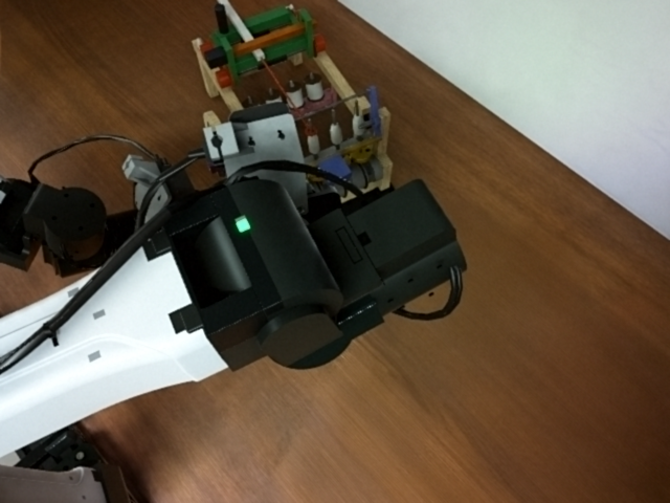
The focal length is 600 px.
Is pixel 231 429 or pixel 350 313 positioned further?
pixel 231 429

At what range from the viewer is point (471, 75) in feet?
3.03

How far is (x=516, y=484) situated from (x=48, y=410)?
0.57 meters

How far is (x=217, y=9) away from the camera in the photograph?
0.79 m

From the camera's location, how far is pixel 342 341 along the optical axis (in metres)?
0.35

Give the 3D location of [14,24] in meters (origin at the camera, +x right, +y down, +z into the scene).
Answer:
(-0.549, -0.388, 1.030)

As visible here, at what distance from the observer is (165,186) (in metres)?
0.64

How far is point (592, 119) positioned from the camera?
802 mm

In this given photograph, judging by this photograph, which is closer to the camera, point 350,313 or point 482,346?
point 350,313

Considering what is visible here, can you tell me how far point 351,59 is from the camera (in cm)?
99.2

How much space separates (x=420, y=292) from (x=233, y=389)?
0.45 metres

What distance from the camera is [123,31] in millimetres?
1022

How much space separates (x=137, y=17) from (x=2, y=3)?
0.24m

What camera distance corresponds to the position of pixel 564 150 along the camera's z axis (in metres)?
0.88

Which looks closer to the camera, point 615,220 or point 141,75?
point 615,220

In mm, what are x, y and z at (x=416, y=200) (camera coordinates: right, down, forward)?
(44, -28, 330)

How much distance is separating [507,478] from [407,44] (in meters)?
0.67

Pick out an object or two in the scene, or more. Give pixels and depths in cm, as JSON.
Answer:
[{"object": "bar", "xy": [257, 45], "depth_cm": 79.7}, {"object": "blue bracket", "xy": [327, 162], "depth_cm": 74.5}, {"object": "rail", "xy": [325, 64], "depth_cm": 85.1}]
